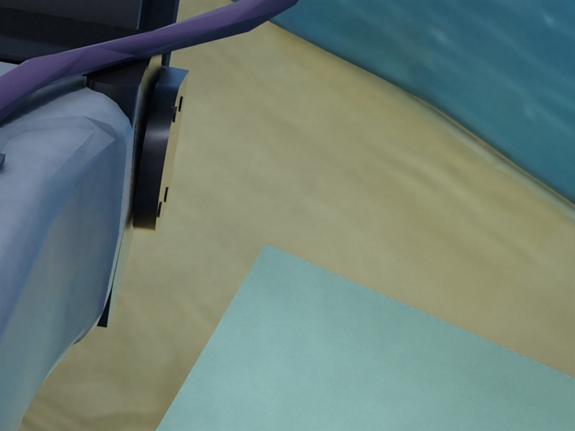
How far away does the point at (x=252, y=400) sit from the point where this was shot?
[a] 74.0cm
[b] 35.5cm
a
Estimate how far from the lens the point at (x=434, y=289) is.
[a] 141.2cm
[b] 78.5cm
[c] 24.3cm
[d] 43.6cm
b
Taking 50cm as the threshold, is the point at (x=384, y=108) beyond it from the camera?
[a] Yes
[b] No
a
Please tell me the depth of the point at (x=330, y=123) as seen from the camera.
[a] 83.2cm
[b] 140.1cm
a
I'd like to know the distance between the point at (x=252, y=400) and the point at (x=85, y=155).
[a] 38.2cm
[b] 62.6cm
a
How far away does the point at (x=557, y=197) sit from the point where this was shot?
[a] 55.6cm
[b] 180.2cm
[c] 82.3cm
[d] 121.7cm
c
